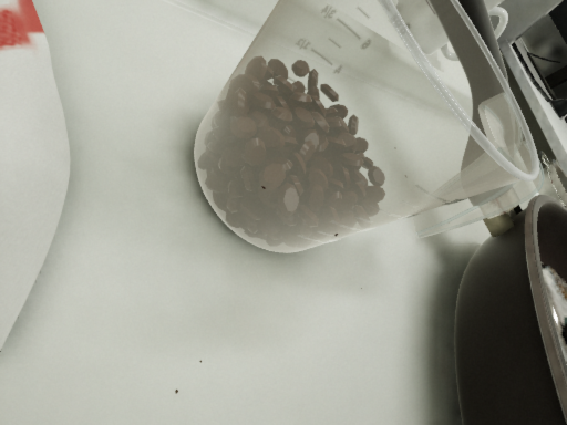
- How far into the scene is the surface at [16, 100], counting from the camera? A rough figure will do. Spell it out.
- Eight centimetres
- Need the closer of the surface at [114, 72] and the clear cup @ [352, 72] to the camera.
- The clear cup @ [352, 72]
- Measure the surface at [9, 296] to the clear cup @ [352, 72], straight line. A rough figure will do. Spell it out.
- Eight centimetres
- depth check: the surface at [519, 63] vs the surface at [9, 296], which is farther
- The surface at [519, 63]
